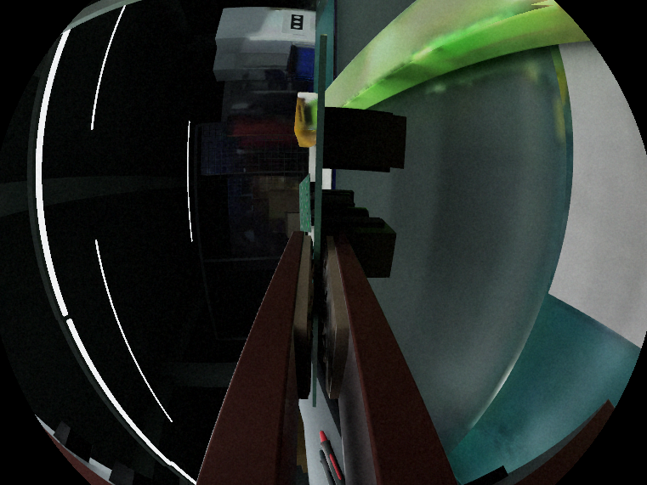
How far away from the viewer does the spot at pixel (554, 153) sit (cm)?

Approximately 7.3 centimeters.

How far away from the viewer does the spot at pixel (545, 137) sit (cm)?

Approximately 7.6 centimeters.

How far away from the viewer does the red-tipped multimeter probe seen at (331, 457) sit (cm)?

Approximately 18.5 centimeters.

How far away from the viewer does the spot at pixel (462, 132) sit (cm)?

Approximately 14.0 centimeters.

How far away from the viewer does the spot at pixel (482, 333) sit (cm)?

Approximately 13.1 centimeters.

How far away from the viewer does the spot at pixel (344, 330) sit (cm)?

Approximately 3.2 centimeters.

